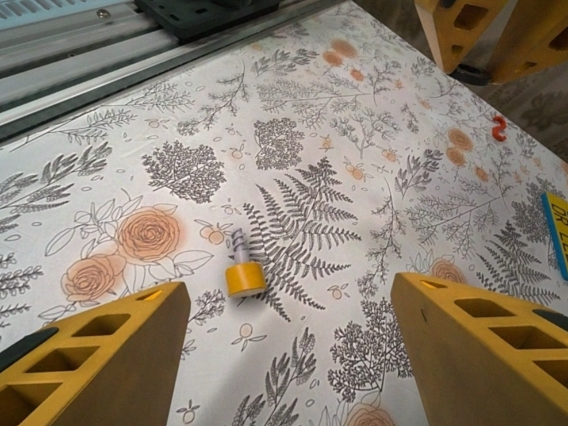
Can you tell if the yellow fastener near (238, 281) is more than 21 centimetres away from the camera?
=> no
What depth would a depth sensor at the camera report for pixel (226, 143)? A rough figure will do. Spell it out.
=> twenty-four centimetres
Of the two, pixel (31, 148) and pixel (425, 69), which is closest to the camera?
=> pixel (31, 148)
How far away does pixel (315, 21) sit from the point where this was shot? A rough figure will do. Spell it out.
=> thirty-nine centimetres
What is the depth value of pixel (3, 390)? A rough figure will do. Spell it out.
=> five centimetres
